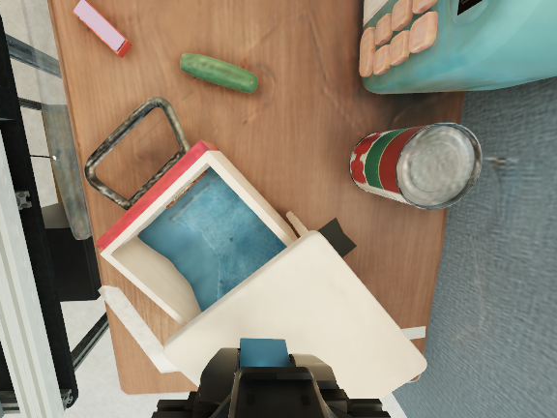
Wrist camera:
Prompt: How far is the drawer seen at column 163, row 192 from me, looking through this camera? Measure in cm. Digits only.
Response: 16.4

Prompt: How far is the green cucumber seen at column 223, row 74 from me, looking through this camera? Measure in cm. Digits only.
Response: 21.1

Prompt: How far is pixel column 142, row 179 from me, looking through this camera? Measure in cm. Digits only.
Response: 23.7

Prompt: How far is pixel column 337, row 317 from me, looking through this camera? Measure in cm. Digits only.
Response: 18.6

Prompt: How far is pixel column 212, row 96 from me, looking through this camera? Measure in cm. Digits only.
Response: 23.1

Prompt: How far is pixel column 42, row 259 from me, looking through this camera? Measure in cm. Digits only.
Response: 26.9

